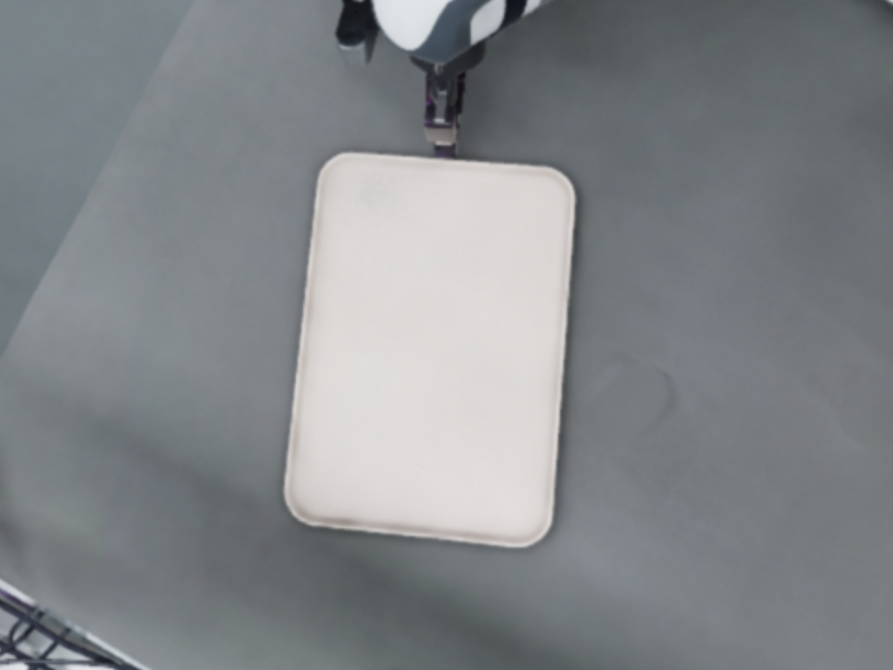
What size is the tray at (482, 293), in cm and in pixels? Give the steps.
Actual size ≈ 37.9 cm
Edge pixels: (415, 535), (444, 160)
Size in the image = √((444 - 415)² + (535 - 160)²) = 376 px
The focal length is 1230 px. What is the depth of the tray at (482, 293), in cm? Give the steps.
Depth = focal length · actual size / size in the image = 1230 · 37.9 / 376 = 124.0 cm
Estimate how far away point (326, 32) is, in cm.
132.1
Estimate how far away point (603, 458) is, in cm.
121.4
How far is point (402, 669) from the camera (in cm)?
119.9
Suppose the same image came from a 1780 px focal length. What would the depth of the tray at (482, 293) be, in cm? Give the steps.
Depth = focal length · actual size / size in the image = 1780 · 37.9 / 376 = 179.4 cm
